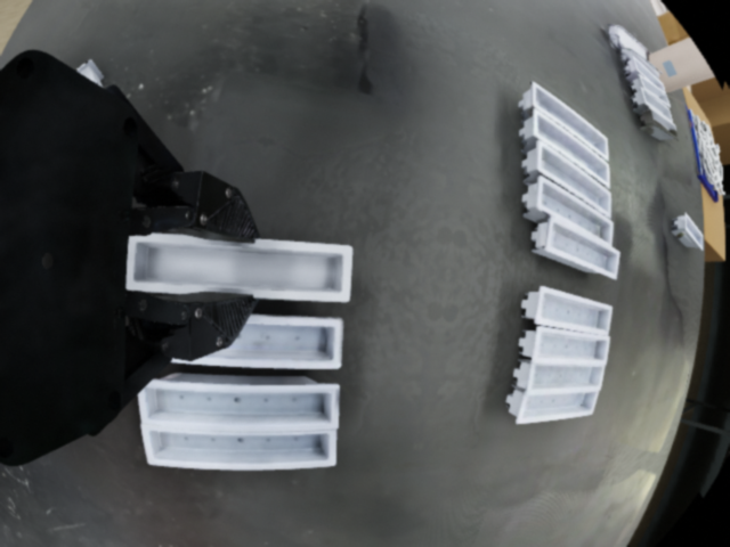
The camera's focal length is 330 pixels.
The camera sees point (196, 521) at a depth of 21.4 cm.
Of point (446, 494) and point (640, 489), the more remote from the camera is point (640, 489).
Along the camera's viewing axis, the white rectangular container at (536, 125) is 26.6 cm out.
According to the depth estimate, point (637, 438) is 41.9 cm from the camera.
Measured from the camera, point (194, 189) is 11.8 cm away.
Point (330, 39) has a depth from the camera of 24.7 cm.
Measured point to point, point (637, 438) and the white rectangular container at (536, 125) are 57.9 cm apart.
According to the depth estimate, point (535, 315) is 26.6 cm from the camera.
